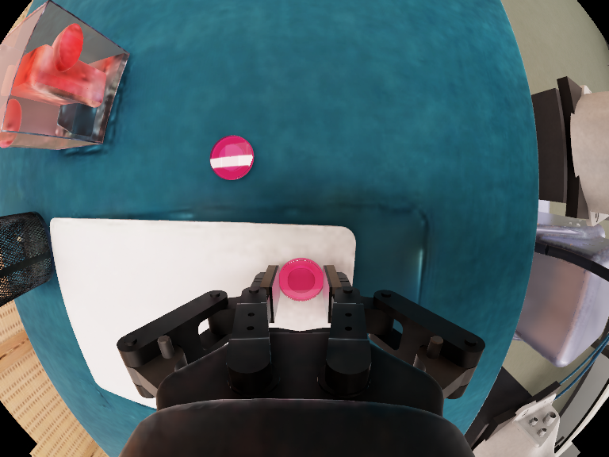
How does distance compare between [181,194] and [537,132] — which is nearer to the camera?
[181,194]

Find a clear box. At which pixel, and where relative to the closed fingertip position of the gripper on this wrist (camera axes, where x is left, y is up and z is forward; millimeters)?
(69,101), offset (159, 121, -58)

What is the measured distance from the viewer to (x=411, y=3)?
0.132m

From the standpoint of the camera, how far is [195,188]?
0.517 ft

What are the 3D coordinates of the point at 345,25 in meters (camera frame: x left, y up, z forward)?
(-0.031, 0.152, 0.138)

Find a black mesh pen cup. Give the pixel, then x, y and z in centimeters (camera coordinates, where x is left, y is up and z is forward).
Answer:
(39, 260), at (26.6, -3.2, 13.9)

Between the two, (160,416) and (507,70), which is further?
(507,70)

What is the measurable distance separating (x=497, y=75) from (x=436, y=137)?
0.356 ft

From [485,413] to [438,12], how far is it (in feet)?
1.843

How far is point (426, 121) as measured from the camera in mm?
153

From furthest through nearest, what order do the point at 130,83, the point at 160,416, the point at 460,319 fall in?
the point at 460,319, the point at 130,83, the point at 160,416

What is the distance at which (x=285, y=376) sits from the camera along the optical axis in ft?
0.199

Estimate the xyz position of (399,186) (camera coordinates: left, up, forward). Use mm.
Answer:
(-66, 30, 161)

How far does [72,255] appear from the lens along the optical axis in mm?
160

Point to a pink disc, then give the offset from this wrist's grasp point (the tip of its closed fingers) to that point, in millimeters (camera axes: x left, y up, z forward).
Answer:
[308, 285], offset (-4, -2, 2)

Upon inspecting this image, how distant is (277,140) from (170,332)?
0.421ft

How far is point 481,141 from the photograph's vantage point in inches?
6.11

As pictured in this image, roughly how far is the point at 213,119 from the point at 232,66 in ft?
0.139

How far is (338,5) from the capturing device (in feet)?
0.440

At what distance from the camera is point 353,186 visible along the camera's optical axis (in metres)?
0.160
